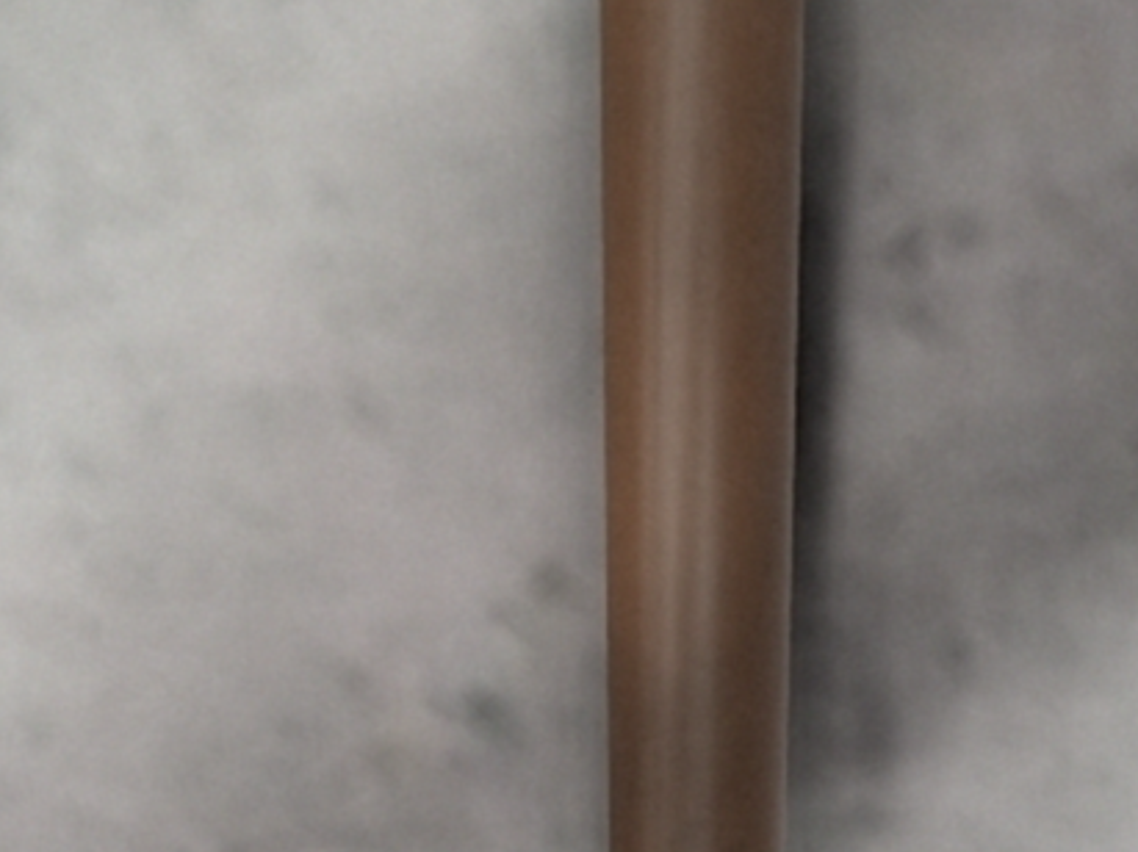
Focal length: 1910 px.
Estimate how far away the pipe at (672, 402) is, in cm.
14.1
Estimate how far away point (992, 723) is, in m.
0.16
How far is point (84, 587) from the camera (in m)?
0.16
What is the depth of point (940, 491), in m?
0.15
